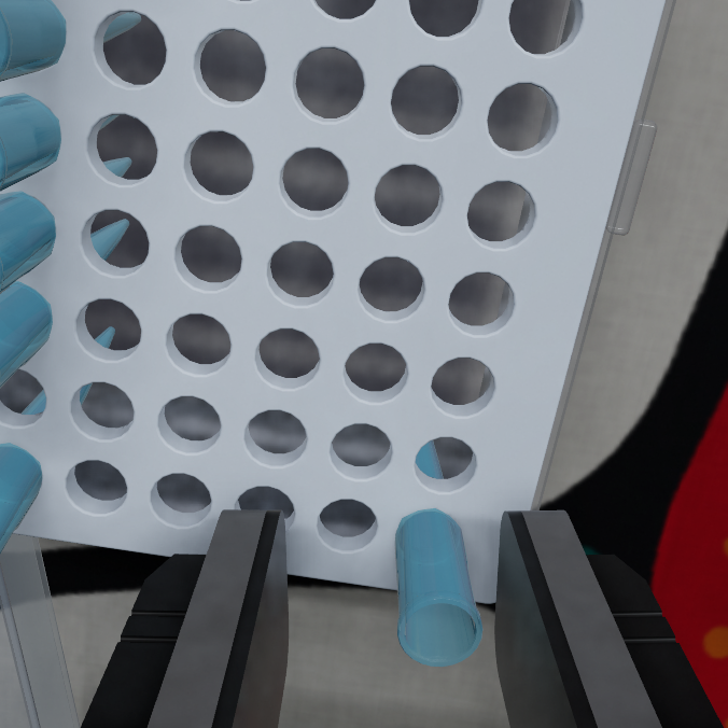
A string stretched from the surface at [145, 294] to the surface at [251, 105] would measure 2.5 centimetres.
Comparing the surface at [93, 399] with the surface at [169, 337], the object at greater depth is the surface at [93, 399].
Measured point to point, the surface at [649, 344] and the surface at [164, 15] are 11.1 centimetres apart.
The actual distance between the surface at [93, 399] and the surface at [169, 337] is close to 5.9 centimetres.
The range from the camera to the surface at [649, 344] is 17.1 centimetres.
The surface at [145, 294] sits 10.6 centimetres from the camera.
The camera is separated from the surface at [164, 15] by 9.6 centimetres.
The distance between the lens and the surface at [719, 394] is 17.5 centimetres.
